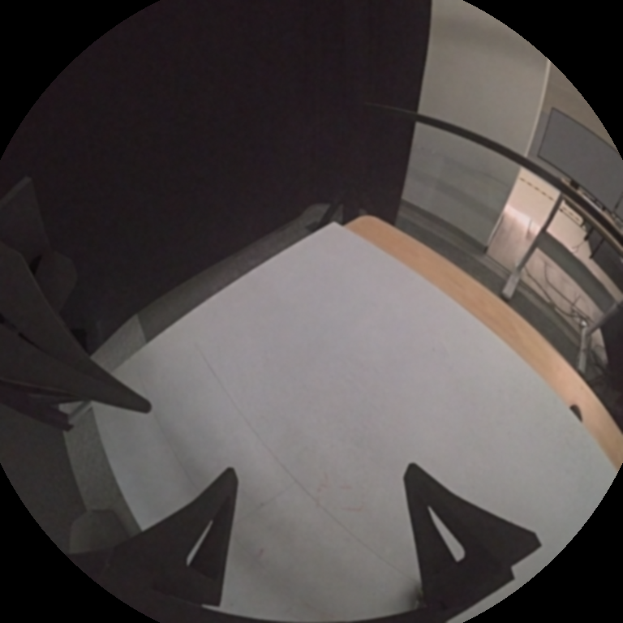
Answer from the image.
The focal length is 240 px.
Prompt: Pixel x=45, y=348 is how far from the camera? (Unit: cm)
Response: 4.0 cm

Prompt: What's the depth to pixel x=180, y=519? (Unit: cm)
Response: 5.3 cm

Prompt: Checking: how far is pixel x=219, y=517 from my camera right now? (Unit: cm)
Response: 7.8 cm

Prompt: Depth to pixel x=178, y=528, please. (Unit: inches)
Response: 1.9 in

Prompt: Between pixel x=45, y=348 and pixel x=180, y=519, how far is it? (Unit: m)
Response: 0.074 m

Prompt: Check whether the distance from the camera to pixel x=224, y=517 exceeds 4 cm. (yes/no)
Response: yes

